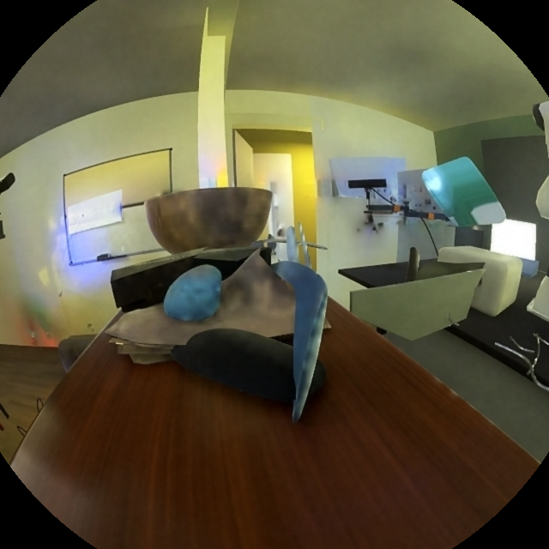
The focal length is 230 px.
How far off is the point at column 143, row 461 from whoever took this picture in mm? about 60 millimeters
how far apart the flat paper bag at column 262, row 302 and the point at column 87, row 358
Measure in mm. about 158 millimeters
Which is closer to where the photo was taken from, the flat paper bag at column 262, row 302 or the point at column 519, row 276? the flat paper bag at column 262, row 302
Tell me how far it is between the blue curved utensil at column 307, row 330 and the point at column 143, row 461. Measure in mm. about 101 millimeters
Guess how far the blue curved utensil at column 307, row 330 is from the lens. Measure in mm. about 108 millimeters
Guess how far the point at column 375, row 422 is from the lens. Measure in mm. about 82 millimeters
Quick one: the point at column 511, row 295 nearer the lens than the point at column 87, row 358? True or false? false
How far back from the lens is the point at column 252, row 238 in mm? about 422 millimeters
